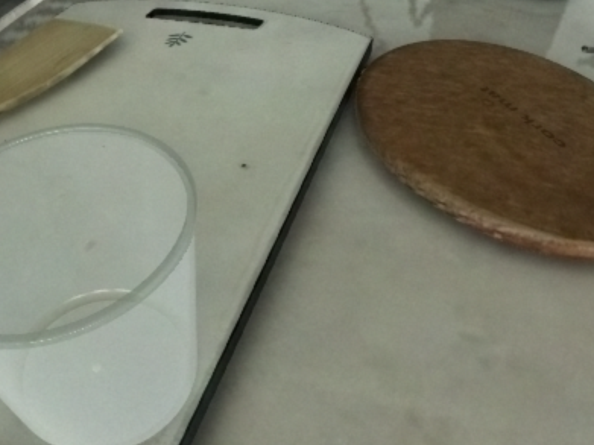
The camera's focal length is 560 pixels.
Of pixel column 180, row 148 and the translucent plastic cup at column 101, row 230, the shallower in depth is the translucent plastic cup at column 101, row 230.
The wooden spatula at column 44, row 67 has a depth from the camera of 0.280 m.
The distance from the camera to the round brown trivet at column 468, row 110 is 0.276 m.
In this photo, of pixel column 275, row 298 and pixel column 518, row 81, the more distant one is pixel column 518, row 81.
